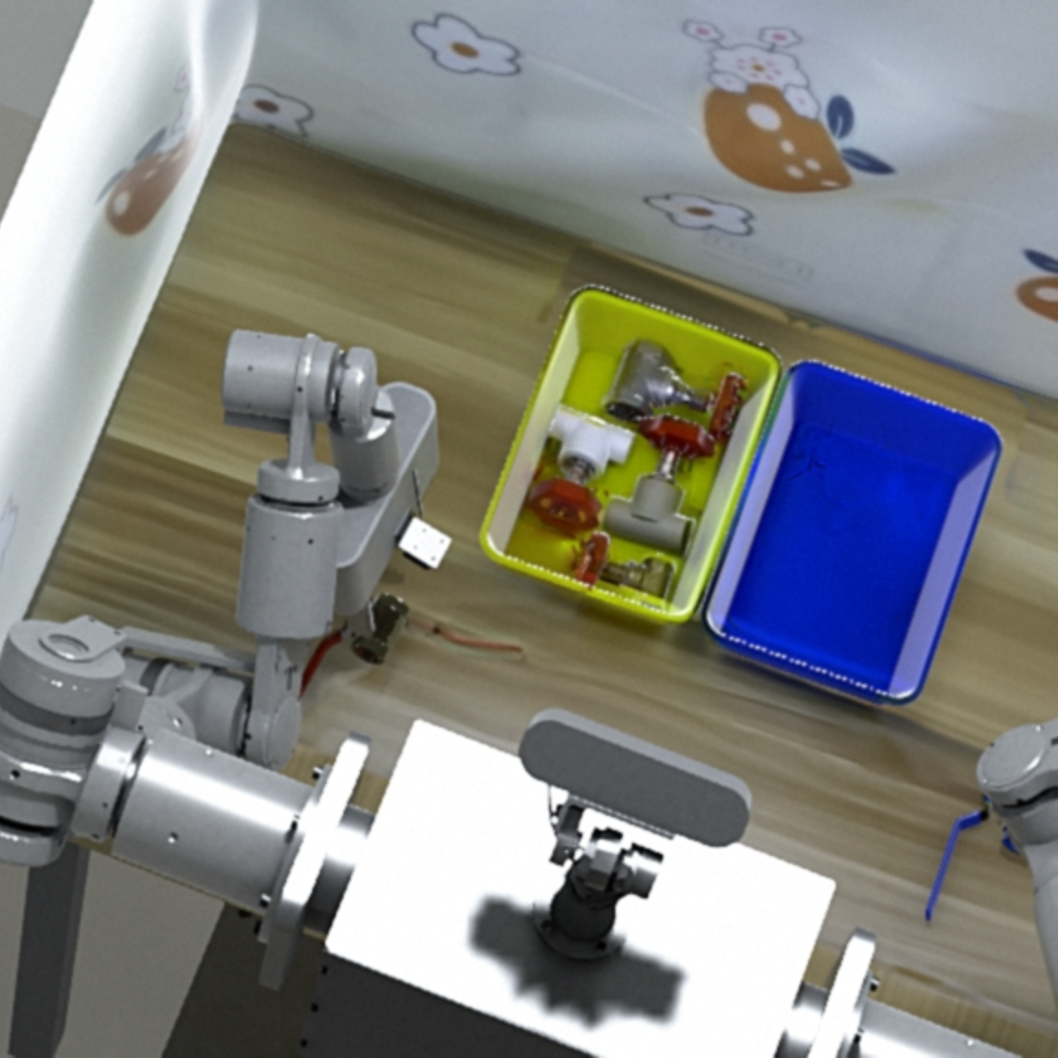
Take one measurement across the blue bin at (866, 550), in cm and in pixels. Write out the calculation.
Physical size ≈ 18.3 cm
Edges: (742, 495), (962, 573)
Size in pixels = √((962 − 742)² + (573 − 495)²) = 233 px
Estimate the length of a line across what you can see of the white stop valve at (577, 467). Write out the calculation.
Physical size ≈ 9.5 cm
Edges: (554, 528), (597, 418)
Size in pixels = √((597 − 554)² + (528 − 418)²) = 118 px
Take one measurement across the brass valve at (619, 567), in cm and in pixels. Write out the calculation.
Physical size ≈ 7.5 cm
Edges: (581, 554), (668, 584)
Size in pixels = √((668 − 581)² + (584 − 554)²) = 92 px
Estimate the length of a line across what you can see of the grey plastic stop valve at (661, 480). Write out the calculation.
Physical size ≈ 10.7 cm
Edges: (641, 547), (680, 418)
Size in pixels = √((680 − 641)² + (547 − 418)²) = 135 px
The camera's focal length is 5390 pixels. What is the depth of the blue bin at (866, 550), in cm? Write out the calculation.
Distance from the camera = focal length × physical size ÷ size in pixels = 5390 × 18.3 ÷ 233 = 423.3 cm
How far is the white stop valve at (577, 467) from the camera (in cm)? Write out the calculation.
Distance from the camera = focal length × physical size ÷ size in pixels = 5390 × 9.5 ÷ 118 = 433.9 cm
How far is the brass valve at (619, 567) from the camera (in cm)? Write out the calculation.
Distance from the camera = focal length × physical size ÷ size in pixels = 5390 × 7.5 ÷ 92 = 439.4 cm
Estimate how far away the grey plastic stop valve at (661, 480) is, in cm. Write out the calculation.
Distance from the camera = focal length × physical size ÷ size in pixels = 5390 × 10.7 ÷ 135 = 427.2 cm
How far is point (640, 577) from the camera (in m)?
4.271
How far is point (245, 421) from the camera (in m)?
3.955
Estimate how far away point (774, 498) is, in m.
4.339
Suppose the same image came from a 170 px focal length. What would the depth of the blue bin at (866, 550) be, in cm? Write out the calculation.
Distance from the camera = focal length × physical size ÷ size in pixels = 170 × 18.3 ÷ 233 = 13.4 cm
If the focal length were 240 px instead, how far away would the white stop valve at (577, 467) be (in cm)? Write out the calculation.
Distance from the camera = focal length × physical size ÷ size in pixels = 240 × 9.5 ÷ 118 = 19.3 cm
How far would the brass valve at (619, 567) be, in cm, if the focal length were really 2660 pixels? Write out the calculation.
Distance from the camera = focal length × physical size ÷ size in pixels = 2660 × 7.5 ÷ 92 = 216.8 cm
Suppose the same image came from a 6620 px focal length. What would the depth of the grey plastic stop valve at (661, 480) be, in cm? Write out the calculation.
Distance from the camera = focal length × physical size ÷ size in pixels = 6620 × 10.7 ÷ 135 = 524.7 cm
